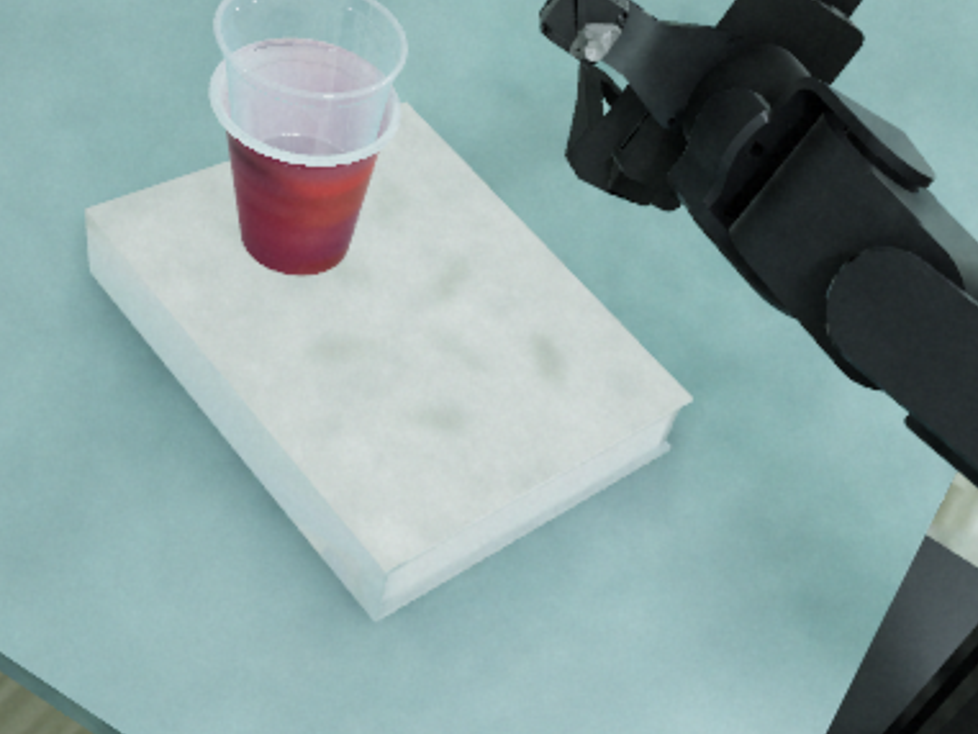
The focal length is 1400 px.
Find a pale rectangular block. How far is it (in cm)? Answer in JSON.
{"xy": [437, 452], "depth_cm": 58.0}
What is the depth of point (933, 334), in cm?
47.3
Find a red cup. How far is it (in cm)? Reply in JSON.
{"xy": [275, 193], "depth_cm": 56.7}
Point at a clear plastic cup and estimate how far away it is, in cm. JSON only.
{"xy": [324, 39], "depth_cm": 57.9}
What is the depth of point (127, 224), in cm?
60.6
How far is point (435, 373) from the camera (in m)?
0.605
